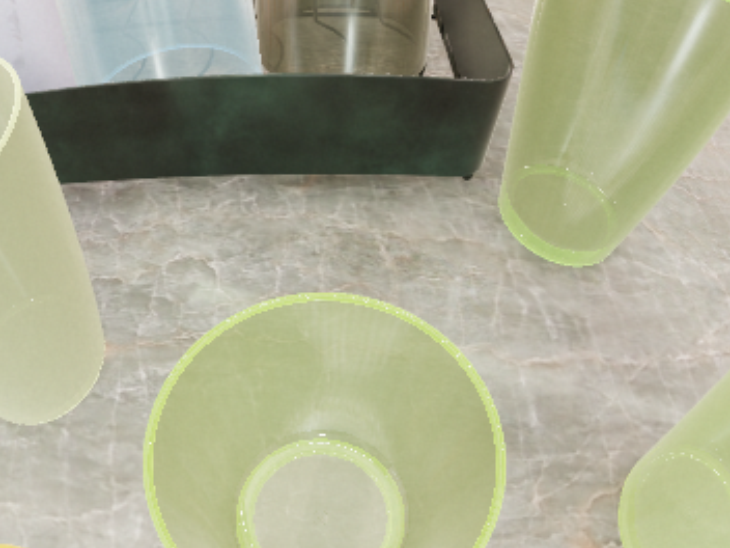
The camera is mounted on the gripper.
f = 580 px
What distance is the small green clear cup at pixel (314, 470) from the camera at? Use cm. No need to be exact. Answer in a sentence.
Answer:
I'd say 18 centimetres.
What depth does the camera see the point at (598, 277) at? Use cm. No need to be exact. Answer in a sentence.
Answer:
It's about 24 centimetres away.
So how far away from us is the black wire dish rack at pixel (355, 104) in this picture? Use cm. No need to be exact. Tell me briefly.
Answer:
Estimated at 20 centimetres.
